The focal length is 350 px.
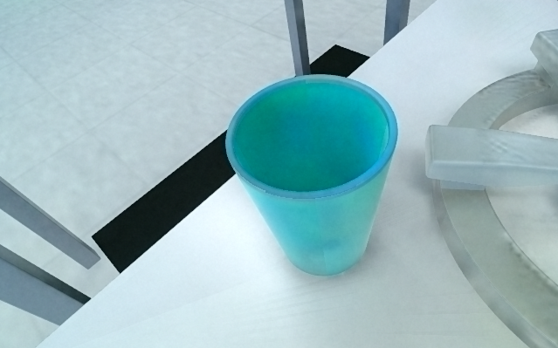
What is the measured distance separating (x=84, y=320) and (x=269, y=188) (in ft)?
0.297

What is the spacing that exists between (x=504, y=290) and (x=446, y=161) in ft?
0.126

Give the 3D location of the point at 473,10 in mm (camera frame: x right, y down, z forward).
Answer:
(111, -93, 194)

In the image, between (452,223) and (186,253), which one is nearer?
(452,223)

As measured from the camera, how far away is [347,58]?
100.1 centimetres

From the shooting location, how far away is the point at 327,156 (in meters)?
0.113

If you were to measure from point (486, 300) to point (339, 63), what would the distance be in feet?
3.177

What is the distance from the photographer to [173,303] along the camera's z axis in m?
0.119

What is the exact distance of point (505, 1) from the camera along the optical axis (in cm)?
19.5

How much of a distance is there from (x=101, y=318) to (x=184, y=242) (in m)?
0.035

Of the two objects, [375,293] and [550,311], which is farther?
[375,293]

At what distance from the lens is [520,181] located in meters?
0.105

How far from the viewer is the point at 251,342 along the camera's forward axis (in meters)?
0.107

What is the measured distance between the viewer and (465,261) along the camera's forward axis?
10.5 centimetres

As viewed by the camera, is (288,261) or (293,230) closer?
(293,230)

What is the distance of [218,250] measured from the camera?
0.128m

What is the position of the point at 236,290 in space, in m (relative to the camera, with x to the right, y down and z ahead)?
(-0.014, 0.038, 0.118)
